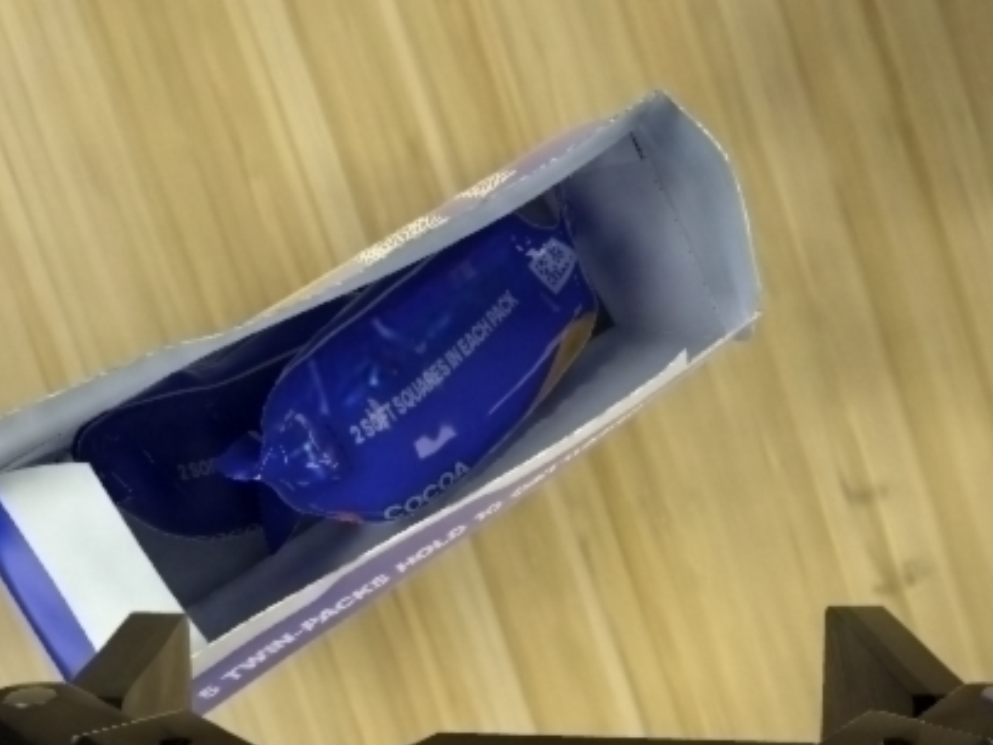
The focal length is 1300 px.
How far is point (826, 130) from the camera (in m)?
0.442
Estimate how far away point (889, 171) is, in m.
0.445
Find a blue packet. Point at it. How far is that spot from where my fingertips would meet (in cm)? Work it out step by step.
Where the fingertips would meet: at (499, 650), depth: about 19.1 cm
Blue packet: at (419, 427), depth: about 34.4 cm
Forward = object depth - fingertip depth = 34.4 - 19.1 = 15.3 cm
Right of the fingertips: about -1.6 cm
Down from the fingertips: about -3.0 cm
Total distance = sqrt(forward^2 + right^2 + down^2) = sqrt(15.3^2 + (-1.6)^2 + (-3.0)^2) = 15.7 cm
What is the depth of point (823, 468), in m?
0.450
